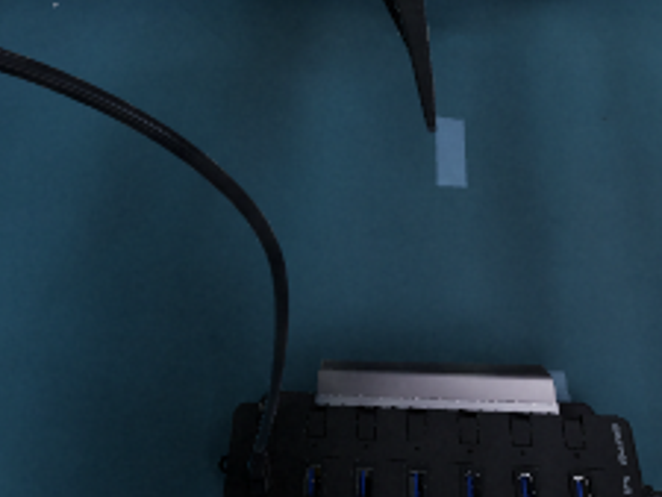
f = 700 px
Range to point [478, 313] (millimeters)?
383 millimeters.

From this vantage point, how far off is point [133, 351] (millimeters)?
370 millimeters.

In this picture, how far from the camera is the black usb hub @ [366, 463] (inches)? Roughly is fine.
11 inches.

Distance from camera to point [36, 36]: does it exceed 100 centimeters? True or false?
False.

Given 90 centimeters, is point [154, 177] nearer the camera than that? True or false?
True.

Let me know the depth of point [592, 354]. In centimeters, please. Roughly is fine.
37 centimeters.

